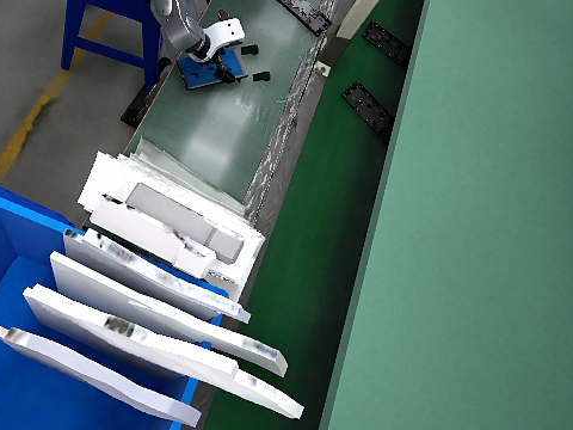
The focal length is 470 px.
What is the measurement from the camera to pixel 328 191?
1.12 metres

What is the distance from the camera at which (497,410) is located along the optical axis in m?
0.51

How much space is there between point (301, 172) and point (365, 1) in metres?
0.41

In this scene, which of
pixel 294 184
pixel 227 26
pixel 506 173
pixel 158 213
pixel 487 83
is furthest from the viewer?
pixel 294 184

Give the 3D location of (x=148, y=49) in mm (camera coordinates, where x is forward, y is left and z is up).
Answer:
(1654, 478, 573)

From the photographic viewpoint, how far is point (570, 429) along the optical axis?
1.759ft

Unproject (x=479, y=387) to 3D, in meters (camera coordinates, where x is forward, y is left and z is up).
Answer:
(0.511, -0.210, -0.188)

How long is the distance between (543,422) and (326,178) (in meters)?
0.71

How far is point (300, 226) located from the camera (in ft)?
3.46

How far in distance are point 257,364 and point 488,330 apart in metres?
0.50

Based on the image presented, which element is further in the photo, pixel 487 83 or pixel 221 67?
pixel 221 67

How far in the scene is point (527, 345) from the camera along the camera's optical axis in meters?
0.56

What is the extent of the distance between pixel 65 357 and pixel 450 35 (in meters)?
0.74

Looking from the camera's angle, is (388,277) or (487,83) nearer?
(388,277)

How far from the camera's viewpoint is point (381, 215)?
54.2 cm

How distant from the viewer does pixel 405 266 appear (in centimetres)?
52.9

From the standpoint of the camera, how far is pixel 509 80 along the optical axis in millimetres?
721
